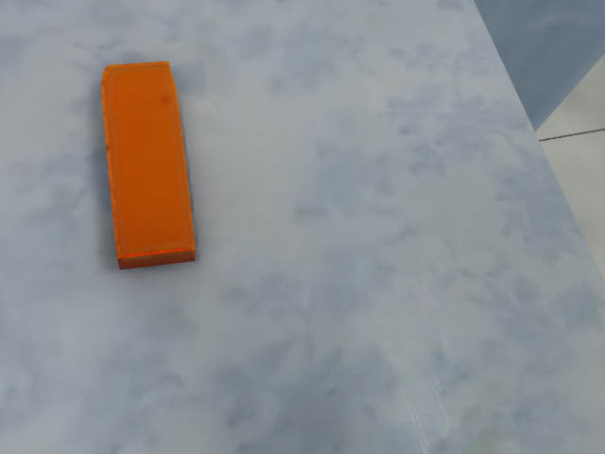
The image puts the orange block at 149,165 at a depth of 0.26m.
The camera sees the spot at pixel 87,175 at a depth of 0.26m.
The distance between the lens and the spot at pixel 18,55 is 0.28m.
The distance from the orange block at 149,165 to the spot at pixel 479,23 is 0.20m.
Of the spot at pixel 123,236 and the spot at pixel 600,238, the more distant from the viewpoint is the spot at pixel 600,238.
